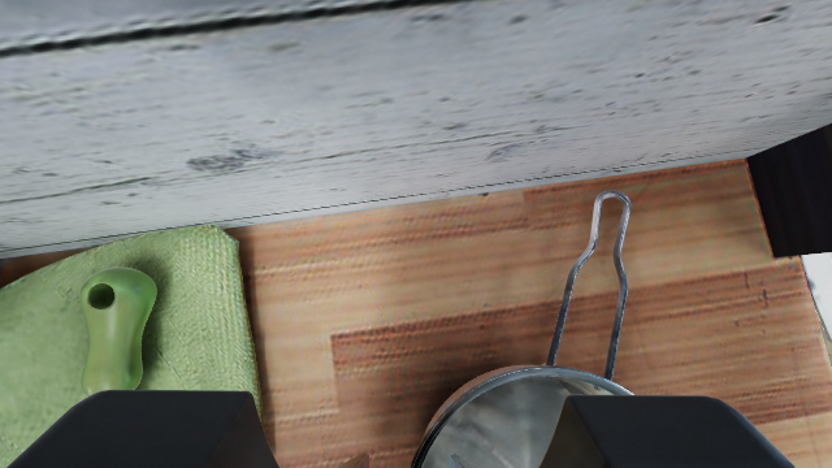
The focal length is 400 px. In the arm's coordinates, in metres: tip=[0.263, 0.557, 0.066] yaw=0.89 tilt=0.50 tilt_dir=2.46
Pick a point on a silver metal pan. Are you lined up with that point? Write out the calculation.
Silver metal pan: pixel (484, 429)
Spot straight below the gripper: (409, 447)
Offset right in the picture ≈ 0.030 m
Offset up in the picture ≈ 0.008 m
Picture right, in the arm's axes = (cos(yaw), sin(yaw)) = (cos(0.89), sin(0.89)) = (0.629, 0.777)
Picture up, in the arm's axes = (-sin(yaw), cos(yaw)) = (-0.777, 0.629)
Move = offset right * picture right + offset up * picture up = 0.030 * (0.629, 0.777) + 0.008 * (-0.777, 0.629) = (0.013, 0.028) m
New position = tip + move = (0.263, 0.557) + (0.013, 0.028) = (0.276, 0.585) m
Distance to move = sqrt(0.013^2 + 0.028^2) = 0.031 m
Lined up (within 0.02 m)? 0.031 >= 0.02, so no
